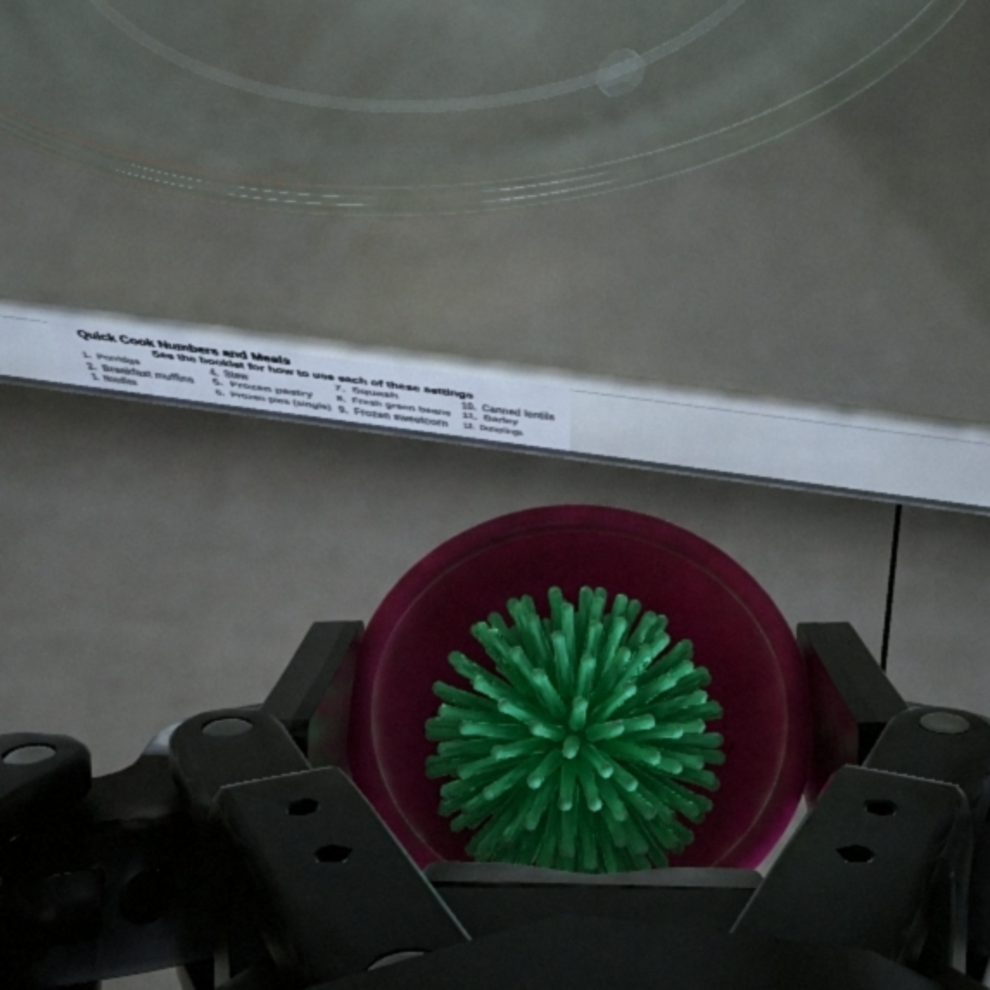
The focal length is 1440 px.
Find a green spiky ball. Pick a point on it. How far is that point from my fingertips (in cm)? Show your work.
Where the fingertips would meet: at (578, 680), depth ≈ 19.8 cm
Green spiky ball: at (546, 747), depth ≈ 18.1 cm
Forward = object depth - fingertip depth = 18.1 - 19.8 = -1.7 cm
Right of the fingertips ≈ -0.4 cm
Down from the fingertips ≈ 0.4 cm
Total distance = √(forward² + right² + down²) = √((-1.7)² + (-0.4)² + 0.4²) = 1.8 cm
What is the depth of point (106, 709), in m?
0.34
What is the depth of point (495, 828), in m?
0.18
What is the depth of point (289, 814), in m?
0.12
